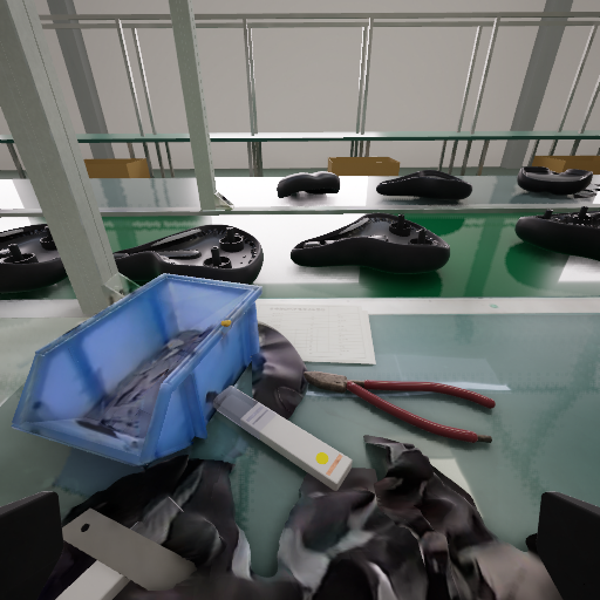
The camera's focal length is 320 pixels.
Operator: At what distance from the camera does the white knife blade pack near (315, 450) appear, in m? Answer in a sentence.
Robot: From where the picture was taken, the white knife blade pack near (315, 450) is about 0.234 m away.
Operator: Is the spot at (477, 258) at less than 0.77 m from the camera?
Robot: Yep
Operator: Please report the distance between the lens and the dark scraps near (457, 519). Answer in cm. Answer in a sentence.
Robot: The estimated depth of the dark scraps near (457, 519) from the camera is 19.1 cm.
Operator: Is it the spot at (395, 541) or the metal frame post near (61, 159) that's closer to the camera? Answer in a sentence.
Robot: Comparing the spot at (395, 541) and the metal frame post near (61, 159), the smaller distance from the camera belongs to the spot at (395, 541).
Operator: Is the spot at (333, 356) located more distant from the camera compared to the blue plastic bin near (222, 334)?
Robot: Yep
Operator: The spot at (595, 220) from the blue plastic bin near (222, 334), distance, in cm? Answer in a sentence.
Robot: The direct distance between the spot at (595, 220) and the blue plastic bin near (222, 334) works out to 78.4 cm.
